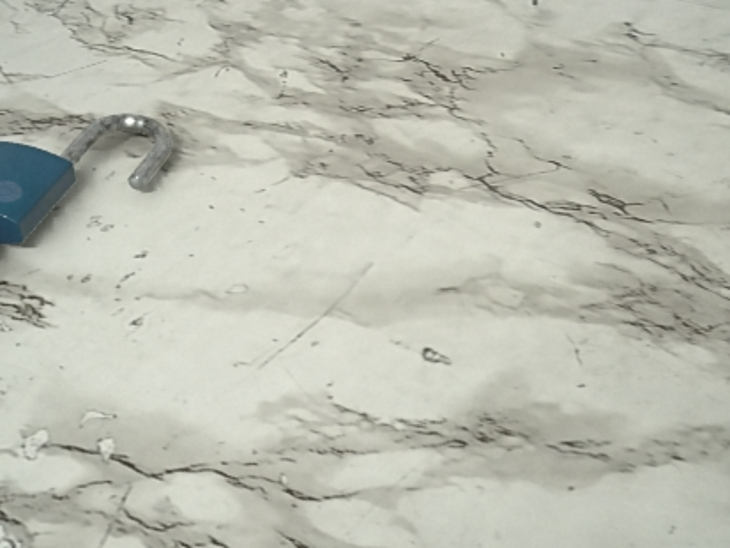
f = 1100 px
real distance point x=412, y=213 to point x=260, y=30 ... 14.1 centimeters
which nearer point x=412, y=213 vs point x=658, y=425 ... point x=658, y=425
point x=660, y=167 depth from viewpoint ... 36.7 centimeters
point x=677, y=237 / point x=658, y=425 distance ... 8.0 centimeters
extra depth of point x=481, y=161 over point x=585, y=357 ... 7.5 centimeters
